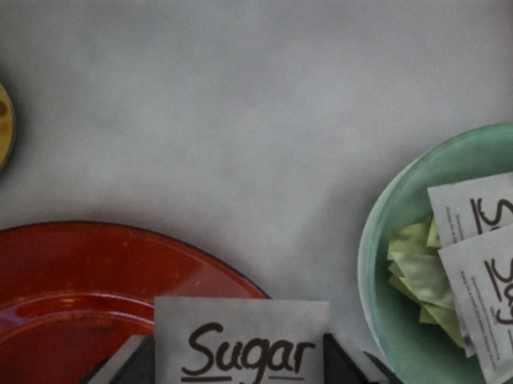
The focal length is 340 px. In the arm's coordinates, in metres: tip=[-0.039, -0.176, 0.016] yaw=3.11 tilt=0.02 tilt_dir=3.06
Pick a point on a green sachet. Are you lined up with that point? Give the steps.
Green sachet: pixel (435, 279)
Where the gripper would land: (240, 314)
Error right in the image ~ 0.081 m
Error up in the image ~ 0.020 m
Image right, in the arm's axes = (cos(yaw), sin(yaw)) = (cos(3.11), sin(3.11)) = (-1.000, 0.032)
Image up, in the arm's axes = (-sin(yaw), cos(yaw)) = (-0.032, -1.000)
Move = error right * image right + error up * image up = 0.081 * (-1.000, 0.032) + 0.020 * (-0.032, -1.000) = (-0.082, -0.017) m
New position = tip + move = (-0.039, -0.176) + (-0.082, -0.017) = (-0.121, -0.193) m
Length of the move = sqrt((-0.082)**2 + (-0.017)**2) = 0.084 m
Lined up (within 0.02 m)? 0.084 >= 0.02, so no
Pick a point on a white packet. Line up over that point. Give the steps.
White packet: pixel (502, 267)
Where the gripper would land: (240, 314)
Error right in the image ~ 0.104 m
Error up in the image ~ 0.025 m
Image right, in the arm's axes = (cos(yaw), sin(yaw)) = (cos(3.11), sin(3.11)) = (-1.000, 0.032)
Image up, in the arm's axes = (-sin(yaw), cos(yaw)) = (-0.032, -1.000)
Move = error right * image right + error up * image up = 0.104 * (-1.000, 0.032) + 0.025 * (-0.032, -1.000) = (-0.105, -0.022) m
New position = tip + move = (-0.039, -0.176) + (-0.105, -0.022) = (-0.144, -0.198) m
Length of the move = sqrt((-0.105)**2 + (-0.022)**2) = 0.107 m
Lined up already (within 0.02 m)? 0.107 >= 0.02, so no
